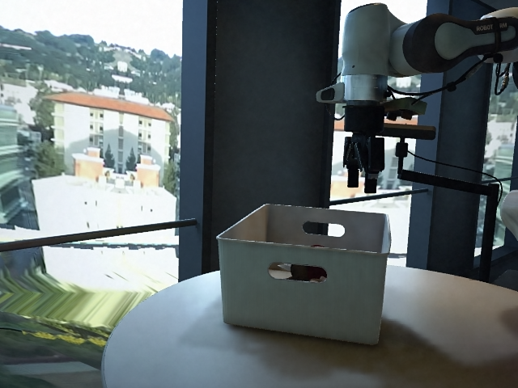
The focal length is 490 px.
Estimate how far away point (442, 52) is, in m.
0.834
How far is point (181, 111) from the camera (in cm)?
250.1
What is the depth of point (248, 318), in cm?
85.6
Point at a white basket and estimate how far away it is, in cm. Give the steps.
Location: (336, 314)
Opposite edges: (219, 258), (385, 280)
Span in the image = sqrt((385 - 219)**2 + (280 - 258)**2) = 167 px
Physical span ~ 27.6 cm
Distance from the camera = focal length * physical span / span in the image = 490 * 27.6 / 167 = 81.0 cm
